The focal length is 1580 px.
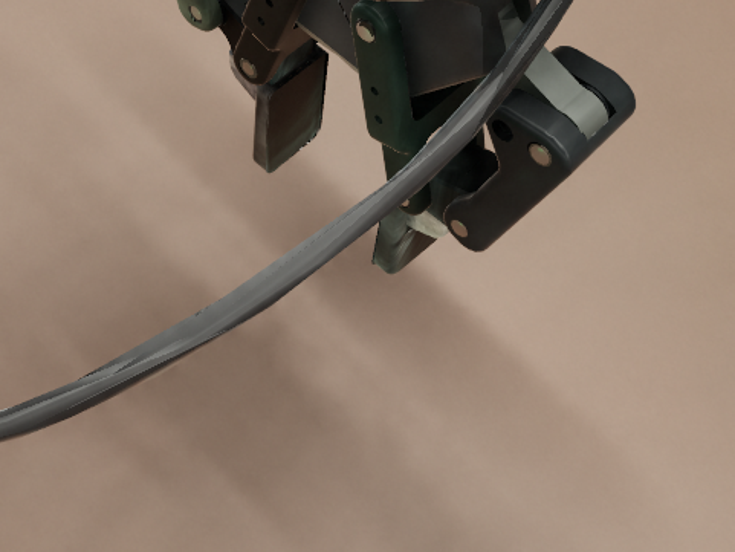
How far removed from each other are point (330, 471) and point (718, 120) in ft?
0.64

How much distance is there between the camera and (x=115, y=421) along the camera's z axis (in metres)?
0.49

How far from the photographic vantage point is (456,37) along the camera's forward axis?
0.34 m

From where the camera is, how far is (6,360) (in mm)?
493

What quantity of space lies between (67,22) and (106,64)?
2.3cm

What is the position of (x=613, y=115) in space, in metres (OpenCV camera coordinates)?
(0.054, -0.035, 0.346)

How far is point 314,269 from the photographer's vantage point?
0.31m

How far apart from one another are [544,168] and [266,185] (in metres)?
0.20

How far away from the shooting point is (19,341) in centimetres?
49.6

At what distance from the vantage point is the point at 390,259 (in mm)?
426

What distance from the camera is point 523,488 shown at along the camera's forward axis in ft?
1.60

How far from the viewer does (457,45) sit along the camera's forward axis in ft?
1.12

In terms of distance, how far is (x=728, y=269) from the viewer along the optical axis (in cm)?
53.3

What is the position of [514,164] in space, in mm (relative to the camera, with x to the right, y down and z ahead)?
(33, -25, 351)

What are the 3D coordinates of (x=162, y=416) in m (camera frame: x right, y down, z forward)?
(-0.063, 0.043, 0.488)
